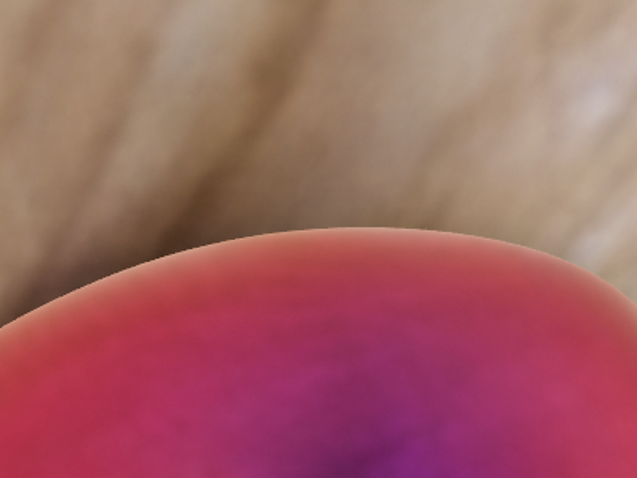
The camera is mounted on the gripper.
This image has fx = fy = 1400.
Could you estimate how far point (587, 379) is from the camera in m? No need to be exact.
0.08 m

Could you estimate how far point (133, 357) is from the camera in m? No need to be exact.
0.08 m

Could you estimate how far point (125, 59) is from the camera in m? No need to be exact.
0.12 m

